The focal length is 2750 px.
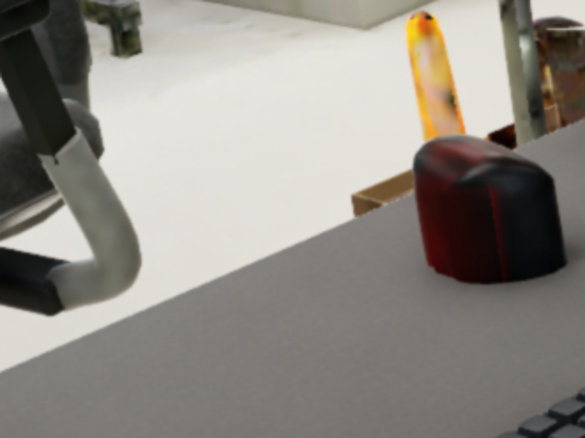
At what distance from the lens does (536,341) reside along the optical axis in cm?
132.9

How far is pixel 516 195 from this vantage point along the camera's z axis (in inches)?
54.53

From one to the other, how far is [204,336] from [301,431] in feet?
0.451

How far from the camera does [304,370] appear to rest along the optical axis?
1.341 meters

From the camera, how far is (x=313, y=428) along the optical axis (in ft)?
4.194

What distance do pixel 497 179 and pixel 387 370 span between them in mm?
123

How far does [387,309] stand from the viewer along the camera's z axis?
4.574ft

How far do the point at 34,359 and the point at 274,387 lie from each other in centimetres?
14.6

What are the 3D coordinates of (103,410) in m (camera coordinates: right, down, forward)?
(-0.091, 0.093, 1.334)

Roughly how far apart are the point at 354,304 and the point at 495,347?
103mm

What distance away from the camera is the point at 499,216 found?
1.388m

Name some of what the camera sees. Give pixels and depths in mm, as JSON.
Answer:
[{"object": "small rounded block", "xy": [481, 207], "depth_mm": 1388}]

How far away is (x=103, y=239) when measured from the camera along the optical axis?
2235mm

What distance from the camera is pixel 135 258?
2.258m

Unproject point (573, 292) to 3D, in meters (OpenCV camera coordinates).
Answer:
(0.141, 0.037, 1.378)
